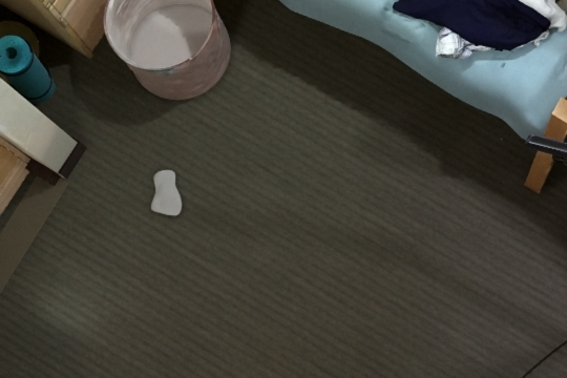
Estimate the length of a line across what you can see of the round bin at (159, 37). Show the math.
Real span ≈ 38.3 cm
Edges: (125, 61), (213, 2)
Span in the image = √((213 − 125)² + (61 − 2)²) = 106 px
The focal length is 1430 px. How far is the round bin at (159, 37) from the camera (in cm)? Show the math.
Distance = focal length × real span / span in the image = 1430 × 38.3 / 106 = 516.7 cm
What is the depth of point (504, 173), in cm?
524.6
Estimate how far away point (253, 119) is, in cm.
530.9
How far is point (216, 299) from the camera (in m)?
5.146
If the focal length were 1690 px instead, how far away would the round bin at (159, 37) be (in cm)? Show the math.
Distance = focal length × real span / span in the image = 1690 × 38.3 / 106 = 610.6 cm
